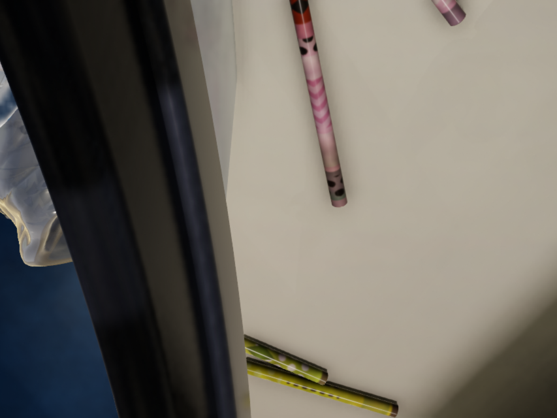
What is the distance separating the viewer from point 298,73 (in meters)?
0.354

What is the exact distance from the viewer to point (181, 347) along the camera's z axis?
0.124 m

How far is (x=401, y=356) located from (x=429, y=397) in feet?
0.119

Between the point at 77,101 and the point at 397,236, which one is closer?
the point at 77,101

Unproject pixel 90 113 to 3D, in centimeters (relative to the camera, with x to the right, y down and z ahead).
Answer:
(-2.2, -1.1, 9.3)

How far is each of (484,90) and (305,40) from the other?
8.3 cm

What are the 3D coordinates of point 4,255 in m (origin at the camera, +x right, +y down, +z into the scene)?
(-0.097, 0.016, 0.280)

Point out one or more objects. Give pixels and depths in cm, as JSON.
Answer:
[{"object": "yellow pencil", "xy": [305, 383], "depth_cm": 45.3}, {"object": "pink pencil", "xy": [338, 198], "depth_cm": 38.0}]

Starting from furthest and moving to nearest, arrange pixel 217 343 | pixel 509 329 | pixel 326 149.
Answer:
pixel 509 329 → pixel 326 149 → pixel 217 343

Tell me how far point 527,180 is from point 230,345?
0.882 ft

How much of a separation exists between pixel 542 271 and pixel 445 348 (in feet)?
0.230

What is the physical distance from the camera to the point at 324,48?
347 millimetres

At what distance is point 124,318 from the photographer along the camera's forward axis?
0.108 metres

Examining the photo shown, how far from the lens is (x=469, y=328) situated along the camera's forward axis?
42.9 centimetres

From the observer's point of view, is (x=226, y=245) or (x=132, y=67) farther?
(x=226, y=245)

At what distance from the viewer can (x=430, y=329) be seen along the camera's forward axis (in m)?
0.432

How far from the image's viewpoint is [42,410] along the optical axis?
0.222m

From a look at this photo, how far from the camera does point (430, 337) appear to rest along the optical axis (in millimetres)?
435
